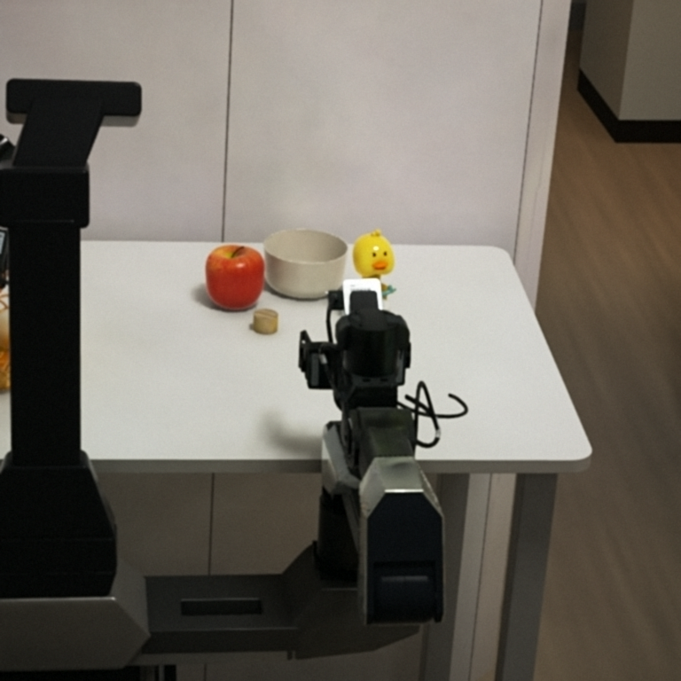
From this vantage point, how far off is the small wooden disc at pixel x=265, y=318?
2.68 metres
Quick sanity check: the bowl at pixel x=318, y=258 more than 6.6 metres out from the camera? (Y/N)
N
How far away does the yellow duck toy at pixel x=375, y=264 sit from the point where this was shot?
2.68 metres
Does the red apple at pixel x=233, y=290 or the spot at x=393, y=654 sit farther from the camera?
the spot at x=393, y=654
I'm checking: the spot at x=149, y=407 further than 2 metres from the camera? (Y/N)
Y
